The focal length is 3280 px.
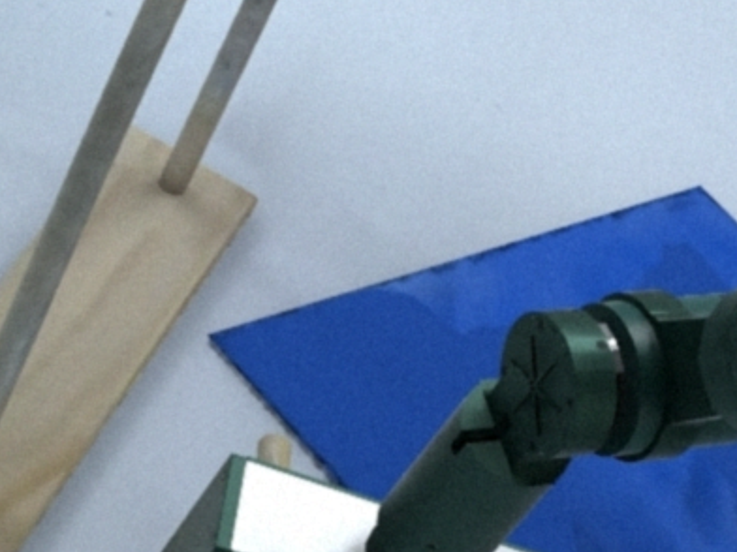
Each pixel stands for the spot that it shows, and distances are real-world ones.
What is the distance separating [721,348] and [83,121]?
27.40 inches

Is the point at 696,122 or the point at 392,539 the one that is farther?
the point at 696,122

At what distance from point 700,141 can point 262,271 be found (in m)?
0.371

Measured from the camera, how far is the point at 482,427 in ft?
3.782

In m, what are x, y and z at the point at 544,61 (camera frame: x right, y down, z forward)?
(0.103, -0.126, 1.925)

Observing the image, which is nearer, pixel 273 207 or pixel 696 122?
pixel 273 207

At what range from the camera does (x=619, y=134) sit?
1.900 m

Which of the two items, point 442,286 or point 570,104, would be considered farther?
point 570,104

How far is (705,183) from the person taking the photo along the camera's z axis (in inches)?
74.76

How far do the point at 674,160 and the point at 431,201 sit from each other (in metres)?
0.196

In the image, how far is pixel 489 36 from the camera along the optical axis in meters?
1.921

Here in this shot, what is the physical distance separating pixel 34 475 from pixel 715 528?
377mm

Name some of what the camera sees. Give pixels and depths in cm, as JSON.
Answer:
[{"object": "light wooden rack", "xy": [6, 397], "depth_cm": 140.4}]

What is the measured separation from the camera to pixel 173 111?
1736 mm

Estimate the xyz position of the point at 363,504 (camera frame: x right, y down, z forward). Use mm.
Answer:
(-2, 86, 1239)

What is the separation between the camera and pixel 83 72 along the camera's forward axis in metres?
1.729

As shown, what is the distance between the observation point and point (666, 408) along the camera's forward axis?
3.679 feet

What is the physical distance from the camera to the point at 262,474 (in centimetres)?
122.8
